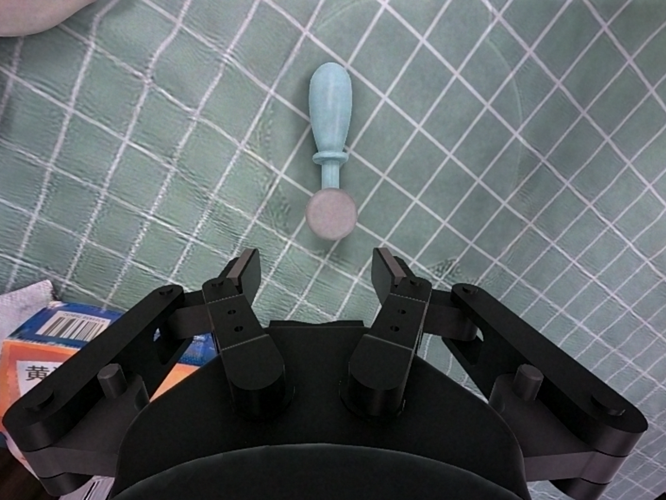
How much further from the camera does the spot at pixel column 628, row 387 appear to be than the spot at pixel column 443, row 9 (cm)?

19.7 cm

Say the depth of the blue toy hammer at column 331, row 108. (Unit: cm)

18.6 cm

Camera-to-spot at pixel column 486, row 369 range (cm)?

9.0 cm

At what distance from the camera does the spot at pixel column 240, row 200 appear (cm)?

22.0 cm

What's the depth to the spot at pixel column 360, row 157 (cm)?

23.4 cm

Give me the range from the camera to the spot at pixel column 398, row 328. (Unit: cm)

7.7 cm

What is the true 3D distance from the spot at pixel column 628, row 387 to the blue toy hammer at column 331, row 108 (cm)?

54.2 cm

